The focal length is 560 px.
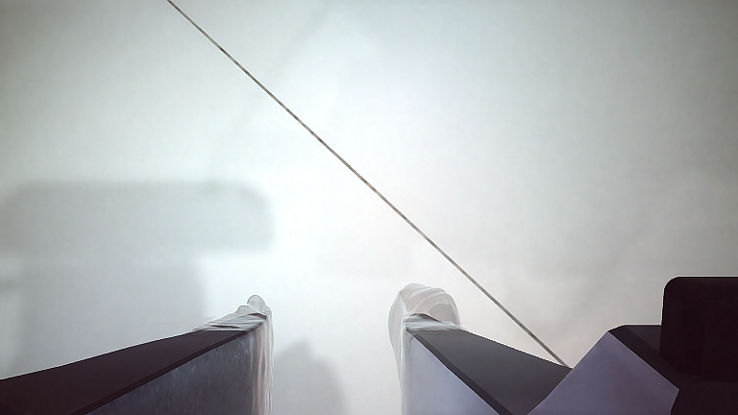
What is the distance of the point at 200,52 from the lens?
0.204 meters

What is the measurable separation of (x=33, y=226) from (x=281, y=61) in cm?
9.9

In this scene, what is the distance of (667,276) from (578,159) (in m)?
0.046

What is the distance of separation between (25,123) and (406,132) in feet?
0.435

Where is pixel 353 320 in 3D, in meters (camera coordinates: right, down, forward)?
(-0.005, 0.035, 0.172)

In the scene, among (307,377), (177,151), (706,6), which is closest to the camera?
(307,377)

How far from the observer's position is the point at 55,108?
7.74 inches

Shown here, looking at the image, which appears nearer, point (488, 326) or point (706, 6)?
point (488, 326)

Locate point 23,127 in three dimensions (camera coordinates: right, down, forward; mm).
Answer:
(-120, -28, 194)

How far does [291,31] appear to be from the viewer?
0.208 m

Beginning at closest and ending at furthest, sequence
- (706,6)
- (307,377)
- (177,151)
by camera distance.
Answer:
(307,377), (177,151), (706,6)

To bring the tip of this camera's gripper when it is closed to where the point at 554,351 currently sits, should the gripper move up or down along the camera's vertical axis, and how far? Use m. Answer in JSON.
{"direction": "down", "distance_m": 0.019}

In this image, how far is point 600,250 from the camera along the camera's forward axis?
180 millimetres

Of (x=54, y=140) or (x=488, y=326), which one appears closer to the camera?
(x=488, y=326)

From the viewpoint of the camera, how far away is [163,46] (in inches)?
8.08

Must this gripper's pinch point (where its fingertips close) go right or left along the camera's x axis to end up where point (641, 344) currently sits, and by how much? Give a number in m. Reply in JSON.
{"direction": "right", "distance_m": 0.017}

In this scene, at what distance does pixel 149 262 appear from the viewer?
0.178 meters

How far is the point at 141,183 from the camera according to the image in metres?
0.187

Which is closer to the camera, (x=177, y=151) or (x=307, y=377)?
(x=307, y=377)

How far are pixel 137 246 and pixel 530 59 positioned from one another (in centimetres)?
15.1

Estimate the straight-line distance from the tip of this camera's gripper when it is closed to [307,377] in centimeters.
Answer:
7.7

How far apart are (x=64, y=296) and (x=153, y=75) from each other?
8.2 cm

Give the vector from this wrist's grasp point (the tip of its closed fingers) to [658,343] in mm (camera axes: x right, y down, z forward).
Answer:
(18, -18, -72)

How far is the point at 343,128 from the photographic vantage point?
0.194m

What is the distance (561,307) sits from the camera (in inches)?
6.83

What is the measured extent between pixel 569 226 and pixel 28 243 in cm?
17.5

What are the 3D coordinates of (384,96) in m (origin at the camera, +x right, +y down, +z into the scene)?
(0.006, -0.039, 0.198)
